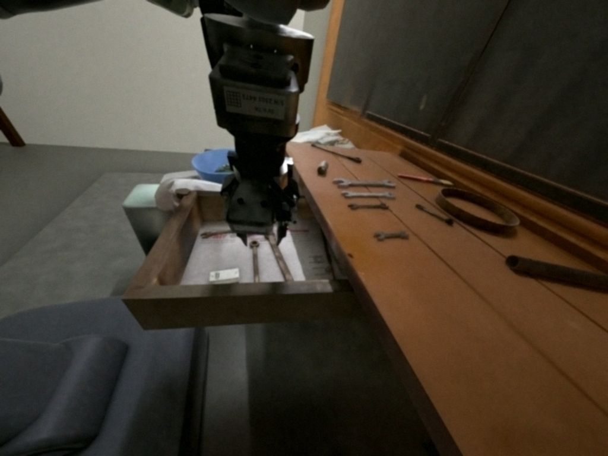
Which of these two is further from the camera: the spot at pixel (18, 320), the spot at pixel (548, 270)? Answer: The spot at pixel (18, 320)
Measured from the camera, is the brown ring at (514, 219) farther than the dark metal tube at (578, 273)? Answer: Yes
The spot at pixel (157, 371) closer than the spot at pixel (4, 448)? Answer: No
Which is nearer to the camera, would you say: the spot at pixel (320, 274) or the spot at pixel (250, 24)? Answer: The spot at pixel (250, 24)
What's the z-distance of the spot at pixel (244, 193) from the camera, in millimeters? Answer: 175 millimeters
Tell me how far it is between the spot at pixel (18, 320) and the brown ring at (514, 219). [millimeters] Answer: 1283 millimeters
